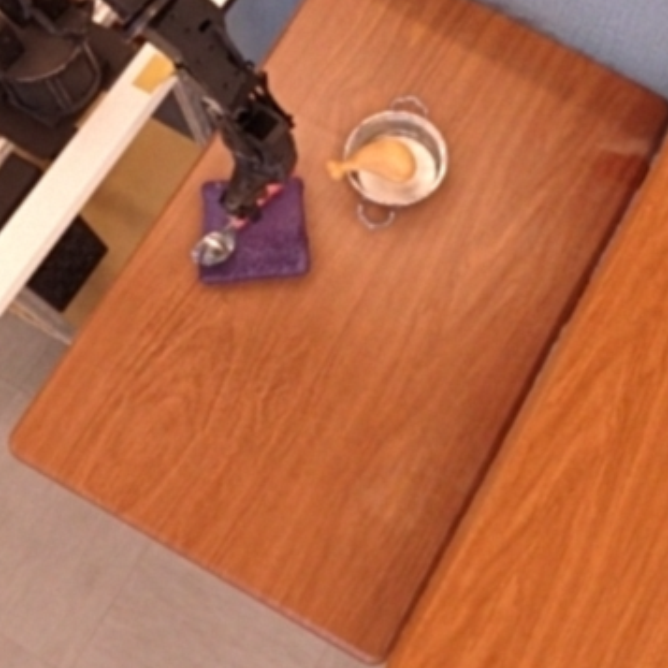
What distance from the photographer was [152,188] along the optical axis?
148.6cm

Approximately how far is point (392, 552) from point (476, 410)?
149 mm

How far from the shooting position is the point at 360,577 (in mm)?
866

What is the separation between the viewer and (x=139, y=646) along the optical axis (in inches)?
57.70

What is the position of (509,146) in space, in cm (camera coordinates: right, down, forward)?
(17.9, -19.0, 96.0)

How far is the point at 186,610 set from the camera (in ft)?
4.83

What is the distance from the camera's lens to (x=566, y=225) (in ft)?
3.06

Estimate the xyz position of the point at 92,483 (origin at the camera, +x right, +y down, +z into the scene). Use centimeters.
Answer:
(-21.1, 13.2, 90.6)

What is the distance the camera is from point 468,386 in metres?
0.90

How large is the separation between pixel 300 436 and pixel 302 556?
0.11 meters

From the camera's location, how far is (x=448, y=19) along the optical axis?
100.2 cm

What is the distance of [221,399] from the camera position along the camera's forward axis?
0.92m

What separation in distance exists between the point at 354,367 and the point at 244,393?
0.10m

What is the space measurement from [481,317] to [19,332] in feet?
3.05

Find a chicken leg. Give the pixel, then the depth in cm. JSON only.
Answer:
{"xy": [401, 163], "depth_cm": 92.3}

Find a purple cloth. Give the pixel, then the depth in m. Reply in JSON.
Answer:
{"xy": [272, 242], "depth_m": 0.933}
